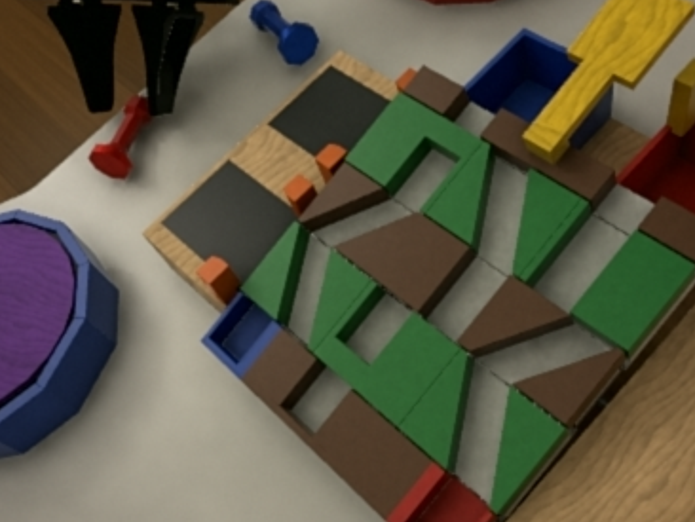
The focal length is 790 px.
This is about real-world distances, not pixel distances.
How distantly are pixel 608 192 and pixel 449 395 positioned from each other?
122 mm

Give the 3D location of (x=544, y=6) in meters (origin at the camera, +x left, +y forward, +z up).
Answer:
(-0.131, 0.535, 0.169)

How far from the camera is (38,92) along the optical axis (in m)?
1.765

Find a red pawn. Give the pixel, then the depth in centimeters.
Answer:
[112,164], 53.1 centimeters

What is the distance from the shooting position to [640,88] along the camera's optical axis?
48.4 centimetres

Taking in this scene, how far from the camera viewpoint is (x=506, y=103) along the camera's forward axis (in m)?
0.492

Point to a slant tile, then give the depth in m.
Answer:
(468, 426), 0.360 m

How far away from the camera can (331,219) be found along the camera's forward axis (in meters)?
0.420

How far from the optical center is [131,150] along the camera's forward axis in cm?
55.7

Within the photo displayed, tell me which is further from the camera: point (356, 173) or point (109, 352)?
point (109, 352)

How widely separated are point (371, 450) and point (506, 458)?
61mm

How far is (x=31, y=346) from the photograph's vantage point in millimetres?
442

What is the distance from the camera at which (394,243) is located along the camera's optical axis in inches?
15.39

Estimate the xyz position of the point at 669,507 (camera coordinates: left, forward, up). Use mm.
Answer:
(-132, 323, -102)

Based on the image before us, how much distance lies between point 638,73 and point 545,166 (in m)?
0.057

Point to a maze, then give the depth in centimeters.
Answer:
(656, 503), 32.5 centimeters

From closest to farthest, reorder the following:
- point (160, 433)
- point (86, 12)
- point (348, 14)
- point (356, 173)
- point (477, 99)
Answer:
1. point (356, 173)
2. point (160, 433)
3. point (477, 99)
4. point (86, 12)
5. point (348, 14)

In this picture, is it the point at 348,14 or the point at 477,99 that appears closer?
the point at 477,99

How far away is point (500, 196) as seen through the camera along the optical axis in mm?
394
